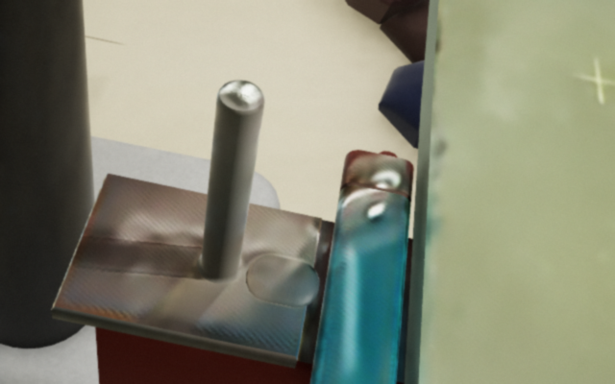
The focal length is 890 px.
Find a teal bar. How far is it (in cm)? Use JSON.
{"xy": [361, 358], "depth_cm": 22.8}
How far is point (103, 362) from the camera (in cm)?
25.2
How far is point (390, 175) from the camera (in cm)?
27.0
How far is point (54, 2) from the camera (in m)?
0.587
